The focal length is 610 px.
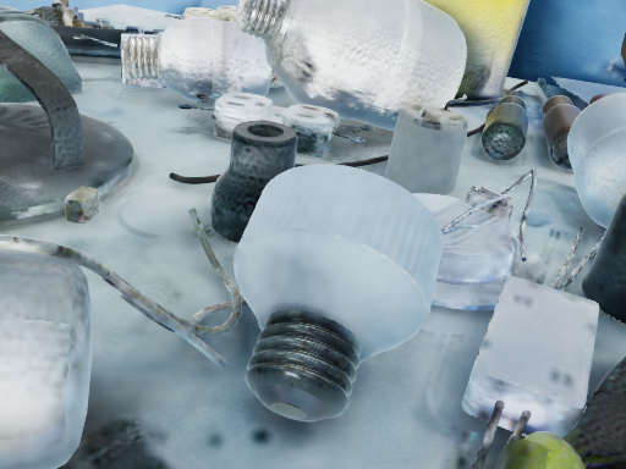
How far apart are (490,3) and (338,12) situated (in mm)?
155

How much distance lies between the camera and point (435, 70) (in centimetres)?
33.1

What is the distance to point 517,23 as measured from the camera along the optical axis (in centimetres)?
44.0

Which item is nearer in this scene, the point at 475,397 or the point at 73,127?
the point at 475,397

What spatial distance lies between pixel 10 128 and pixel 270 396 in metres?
0.201

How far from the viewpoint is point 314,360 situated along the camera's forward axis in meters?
0.140

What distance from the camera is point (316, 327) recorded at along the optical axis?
0.474 feet

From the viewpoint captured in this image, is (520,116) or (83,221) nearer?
(83,221)

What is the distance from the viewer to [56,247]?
4.92 inches

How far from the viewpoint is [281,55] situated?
1.053 ft

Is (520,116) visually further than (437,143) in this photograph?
Yes

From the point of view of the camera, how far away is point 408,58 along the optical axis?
0.322 metres

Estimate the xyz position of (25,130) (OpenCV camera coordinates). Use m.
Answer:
(-0.129, -0.047, 0.276)

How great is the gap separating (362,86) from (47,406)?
248 millimetres

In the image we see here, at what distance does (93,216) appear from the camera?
0.236m

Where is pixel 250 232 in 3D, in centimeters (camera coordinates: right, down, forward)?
(-1.6, 0.0, 15.6)
